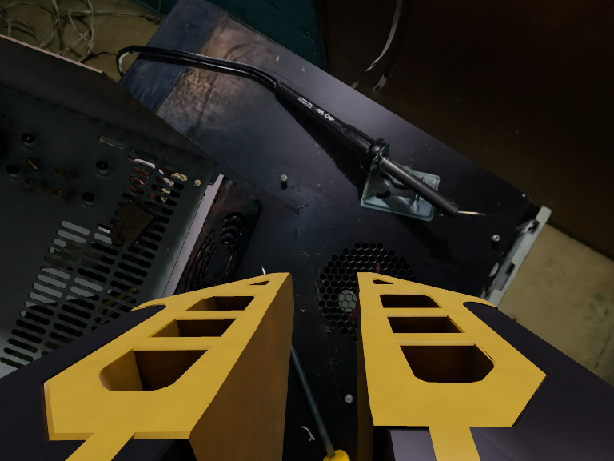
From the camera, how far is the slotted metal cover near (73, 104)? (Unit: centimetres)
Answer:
Seen from the camera, the slotted metal cover near (73, 104) lies at a depth of 16.4 centimetres.
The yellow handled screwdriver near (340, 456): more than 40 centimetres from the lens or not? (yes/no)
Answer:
no
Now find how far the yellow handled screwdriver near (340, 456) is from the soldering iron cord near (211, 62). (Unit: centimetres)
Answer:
The vector from the soldering iron cord near (211, 62) to the yellow handled screwdriver near (340, 456) has a length of 32.4 centimetres.
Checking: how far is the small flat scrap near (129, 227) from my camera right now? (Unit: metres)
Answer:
From where the picture was taken, the small flat scrap near (129, 227) is about 0.175 metres away.
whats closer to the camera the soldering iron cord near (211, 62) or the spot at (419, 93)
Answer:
In the comparison between the soldering iron cord near (211, 62) and the spot at (419, 93), the closer to the camera is the soldering iron cord near (211, 62).
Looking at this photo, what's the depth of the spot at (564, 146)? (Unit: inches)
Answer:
The spot at (564, 146) sits 16.1 inches from the camera.
